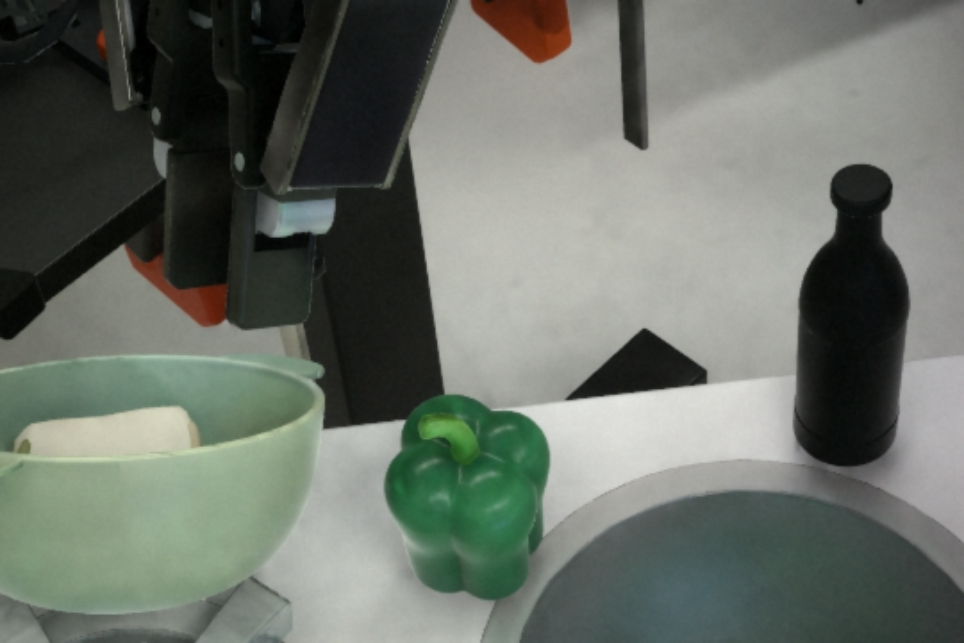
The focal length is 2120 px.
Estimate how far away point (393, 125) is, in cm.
50.1
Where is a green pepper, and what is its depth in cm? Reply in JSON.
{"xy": [479, 484], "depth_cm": 59.7}
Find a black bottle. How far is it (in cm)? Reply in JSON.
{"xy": [843, 299], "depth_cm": 60.6}
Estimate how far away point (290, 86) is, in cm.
49.0
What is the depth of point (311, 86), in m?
0.483
